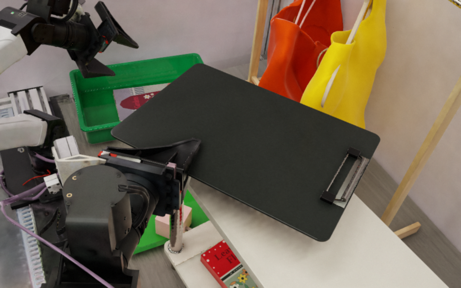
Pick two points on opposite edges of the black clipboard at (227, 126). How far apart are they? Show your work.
Actual size ≈ 30.9 cm
Endpoints: (159, 92), (354, 191)
Apparent size = √((354 − 159)² + (191 − 92)²) = 219 px
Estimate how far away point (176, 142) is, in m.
0.57
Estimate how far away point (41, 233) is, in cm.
47.5
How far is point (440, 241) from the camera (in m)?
1.04
